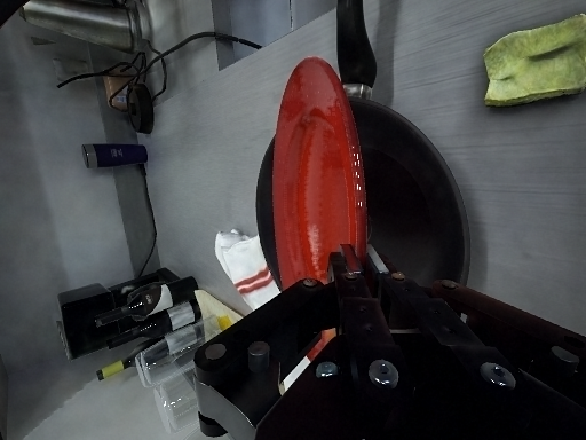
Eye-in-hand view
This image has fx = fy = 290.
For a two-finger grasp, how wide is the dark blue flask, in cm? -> Just about 7.7 cm.
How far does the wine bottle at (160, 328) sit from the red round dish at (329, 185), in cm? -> It comes to 81.4 cm.
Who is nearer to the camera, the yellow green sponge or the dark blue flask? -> Pretty sure it's the yellow green sponge.
